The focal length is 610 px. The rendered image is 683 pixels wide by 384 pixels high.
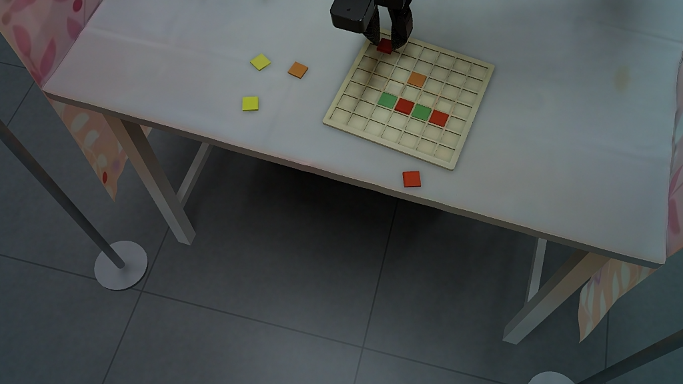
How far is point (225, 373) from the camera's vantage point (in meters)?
1.50

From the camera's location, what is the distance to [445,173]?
922 mm

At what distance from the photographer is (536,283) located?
1.44 m

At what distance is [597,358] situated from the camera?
152.7 cm

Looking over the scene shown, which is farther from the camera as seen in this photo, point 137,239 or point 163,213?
point 137,239

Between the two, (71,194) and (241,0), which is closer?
(241,0)

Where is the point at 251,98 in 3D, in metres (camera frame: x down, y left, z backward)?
(-0.152, 0.145, -0.980)

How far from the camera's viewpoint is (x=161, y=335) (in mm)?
1546

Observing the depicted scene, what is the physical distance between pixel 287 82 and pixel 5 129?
0.49 m

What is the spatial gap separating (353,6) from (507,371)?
1.08 metres

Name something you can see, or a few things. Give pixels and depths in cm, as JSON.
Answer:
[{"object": "cream grid board", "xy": [466, 75], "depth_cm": 100.2}]

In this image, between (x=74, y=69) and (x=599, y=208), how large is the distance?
866 millimetres

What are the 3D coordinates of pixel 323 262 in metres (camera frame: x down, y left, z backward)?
(0.191, 0.048, -1.641)

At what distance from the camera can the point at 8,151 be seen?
5.894 ft

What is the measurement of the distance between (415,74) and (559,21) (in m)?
0.29

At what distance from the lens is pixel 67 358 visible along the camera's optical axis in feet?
4.98

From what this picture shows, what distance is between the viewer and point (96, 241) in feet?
4.77

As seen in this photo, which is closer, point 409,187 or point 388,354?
point 409,187
